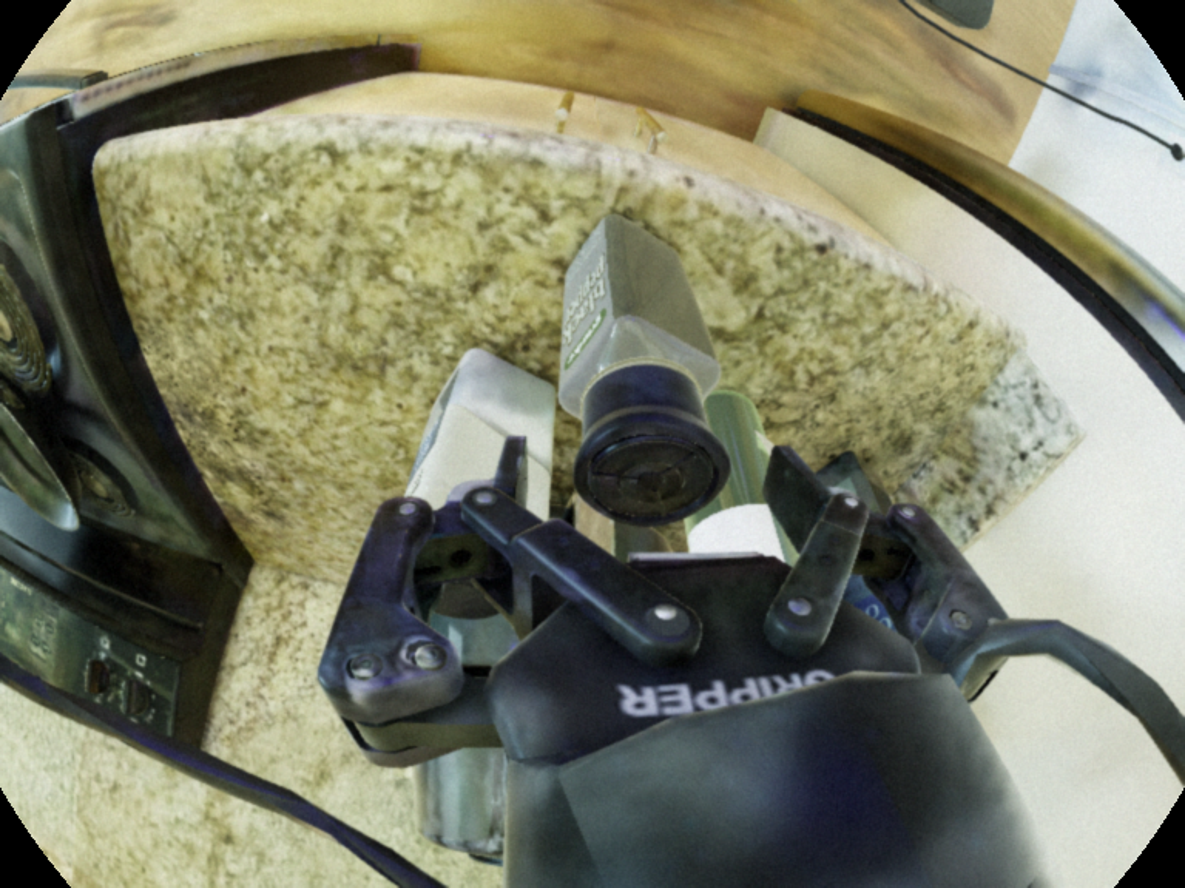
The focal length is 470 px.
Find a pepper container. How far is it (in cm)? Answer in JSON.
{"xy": [614, 358], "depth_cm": 17.3}
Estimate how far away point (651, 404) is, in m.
0.153
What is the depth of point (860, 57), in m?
0.743
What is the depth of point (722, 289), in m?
0.287
